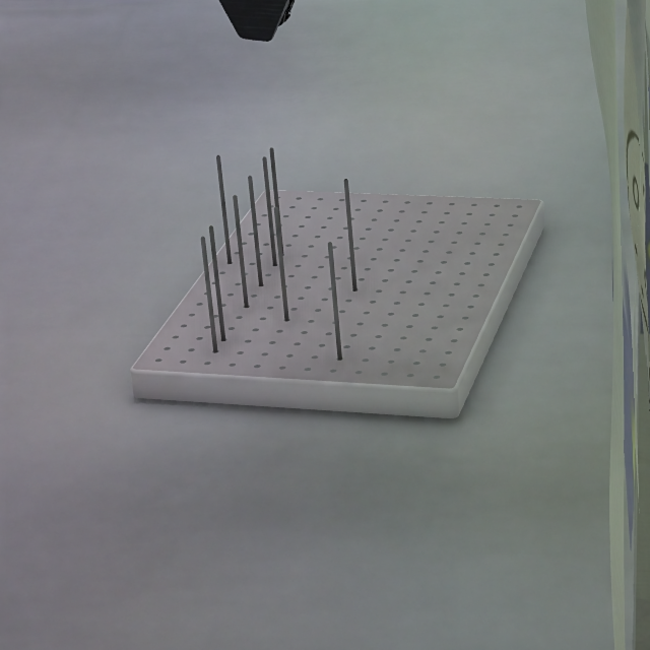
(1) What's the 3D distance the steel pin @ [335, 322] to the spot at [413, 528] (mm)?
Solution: 110 millimetres
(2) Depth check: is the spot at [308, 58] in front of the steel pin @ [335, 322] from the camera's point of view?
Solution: No
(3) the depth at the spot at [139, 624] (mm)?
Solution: 703 millimetres
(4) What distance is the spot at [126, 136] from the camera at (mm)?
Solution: 1101 millimetres
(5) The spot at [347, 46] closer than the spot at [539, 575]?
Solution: No
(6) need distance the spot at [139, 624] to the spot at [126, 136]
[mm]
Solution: 441 millimetres
